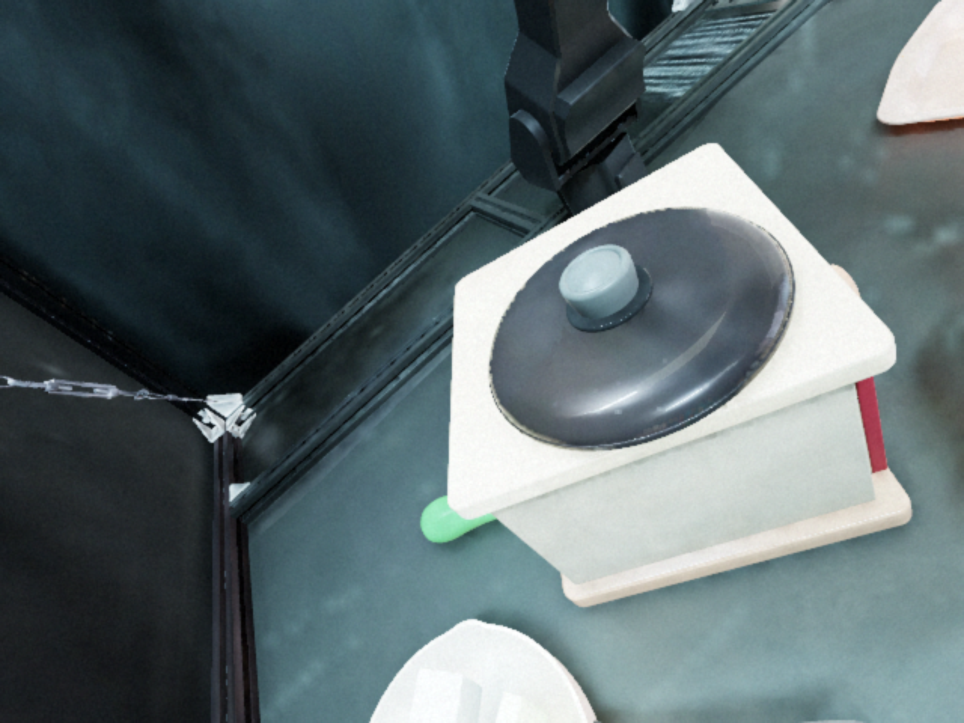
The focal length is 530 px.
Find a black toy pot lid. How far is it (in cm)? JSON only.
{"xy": [657, 314], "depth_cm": 17.6}
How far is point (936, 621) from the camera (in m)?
0.184
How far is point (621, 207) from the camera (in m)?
0.255
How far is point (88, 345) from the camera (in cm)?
50.1
